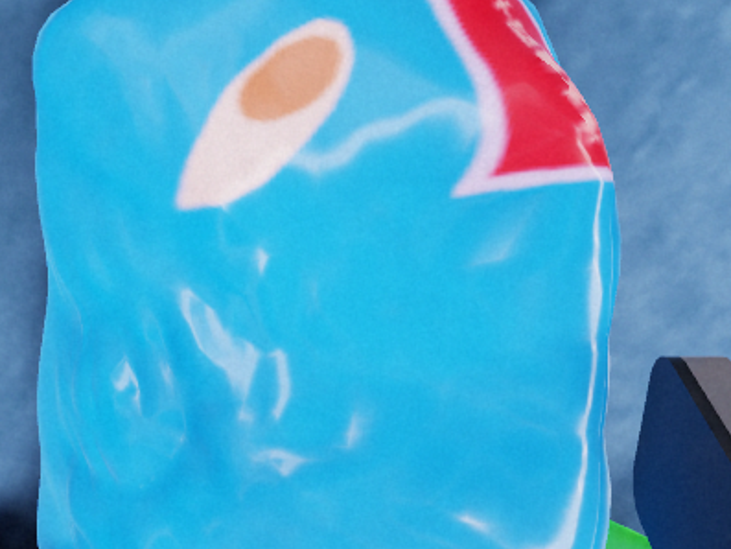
Operator: What is the depth value of point [420, 256] in centimetres? A rough figure will do.
Robot: around 13 cm
Operator: Please identify which of point [645, 367] and point [628, 70] is nearest the camera.
Robot: point [628, 70]
Operator: Estimate how far from the lens point [212, 282] is. Report lengths in centimetres. A rough figure will do.
Robot: around 14 cm
